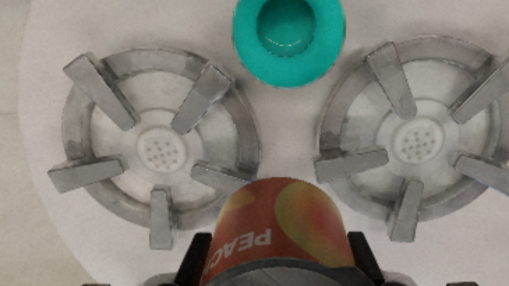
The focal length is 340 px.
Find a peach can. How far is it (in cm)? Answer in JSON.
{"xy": [271, 218], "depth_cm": 12.8}
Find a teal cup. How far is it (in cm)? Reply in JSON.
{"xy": [300, 42], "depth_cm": 20.6}
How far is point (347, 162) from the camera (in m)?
0.214
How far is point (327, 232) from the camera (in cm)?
12.8
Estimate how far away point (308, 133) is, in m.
0.233
